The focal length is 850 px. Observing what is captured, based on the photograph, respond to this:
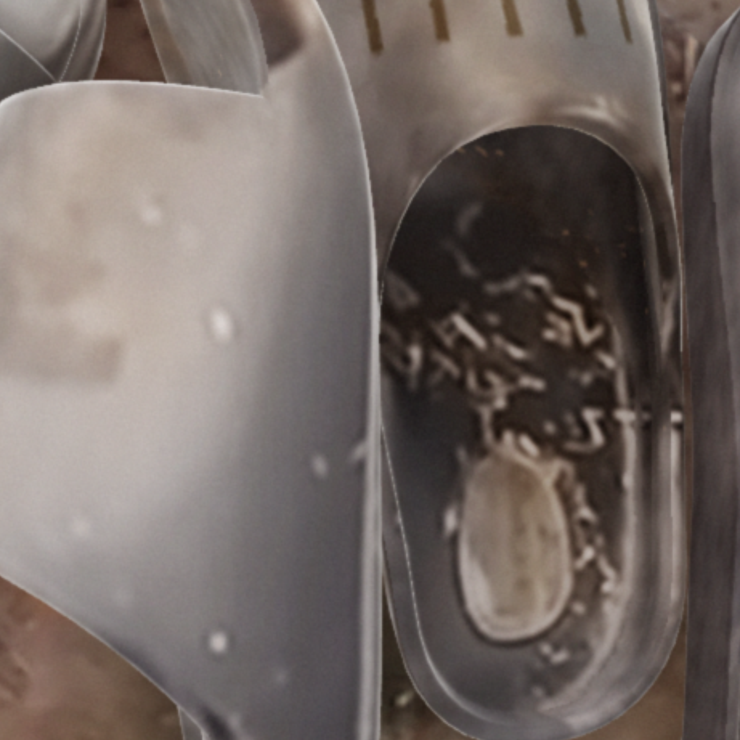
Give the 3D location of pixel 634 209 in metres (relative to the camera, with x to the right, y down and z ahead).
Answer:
(0.074, -0.043, 0.227)

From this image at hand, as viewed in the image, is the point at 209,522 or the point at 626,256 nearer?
the point at 209,522

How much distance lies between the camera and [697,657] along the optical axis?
0.234 metres

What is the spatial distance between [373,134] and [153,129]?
6.9 centimetres

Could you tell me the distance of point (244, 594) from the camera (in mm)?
133

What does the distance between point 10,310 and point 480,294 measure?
129 millimetres

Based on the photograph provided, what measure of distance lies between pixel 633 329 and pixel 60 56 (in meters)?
0.174

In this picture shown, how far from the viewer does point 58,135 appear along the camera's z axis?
0.130 meters

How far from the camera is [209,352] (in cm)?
12.9

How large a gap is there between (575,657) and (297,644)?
113 millimetres

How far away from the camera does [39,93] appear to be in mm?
135

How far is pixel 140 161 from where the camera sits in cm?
12.8

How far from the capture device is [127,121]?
0.128 meters

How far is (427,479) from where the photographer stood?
218mm

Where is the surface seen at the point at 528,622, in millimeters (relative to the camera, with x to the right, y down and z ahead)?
(43, 68, 221)
